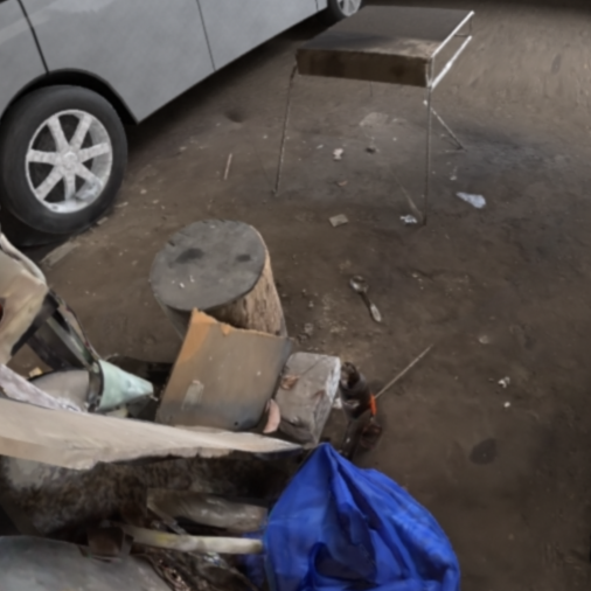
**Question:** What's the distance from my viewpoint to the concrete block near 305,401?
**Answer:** 1047 mm

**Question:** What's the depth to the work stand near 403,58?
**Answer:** 1231 mm

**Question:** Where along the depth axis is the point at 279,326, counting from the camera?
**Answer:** 1209 mm

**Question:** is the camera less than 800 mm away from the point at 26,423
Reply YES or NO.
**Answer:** YES

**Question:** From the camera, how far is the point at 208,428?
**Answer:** 864 mm

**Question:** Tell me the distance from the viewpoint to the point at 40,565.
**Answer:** 550 mm

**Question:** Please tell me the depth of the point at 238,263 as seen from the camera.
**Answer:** 1047 mm

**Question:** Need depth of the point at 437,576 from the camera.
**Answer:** 731 mm

